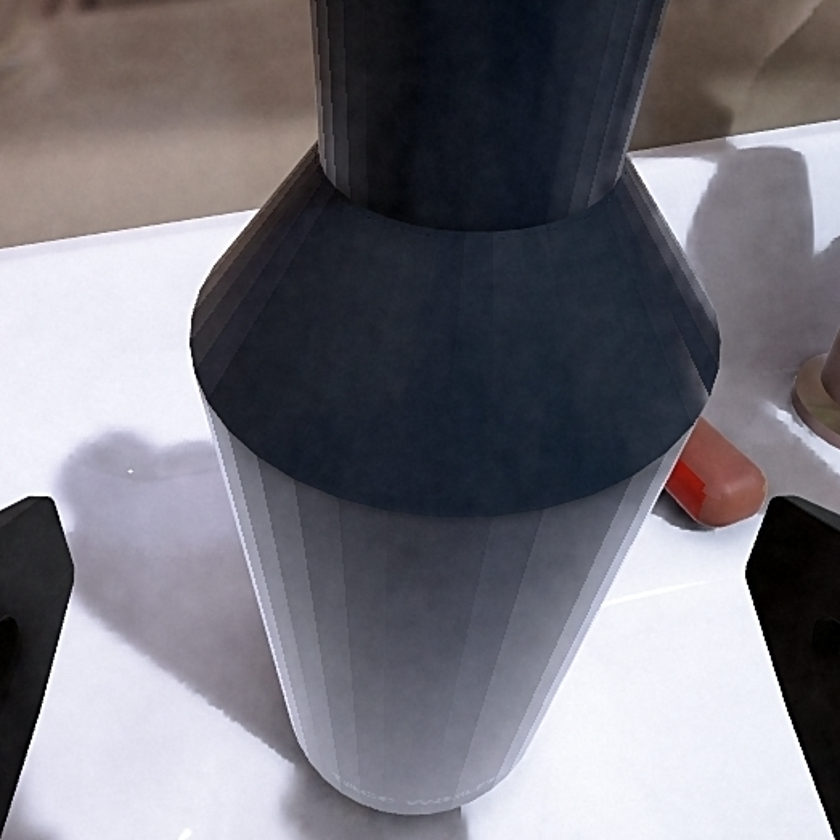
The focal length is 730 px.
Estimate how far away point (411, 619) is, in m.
0.08
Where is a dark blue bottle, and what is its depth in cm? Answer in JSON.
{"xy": [550, 397], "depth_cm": 6.4}
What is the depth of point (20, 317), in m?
0.21
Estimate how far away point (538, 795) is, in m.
0.17
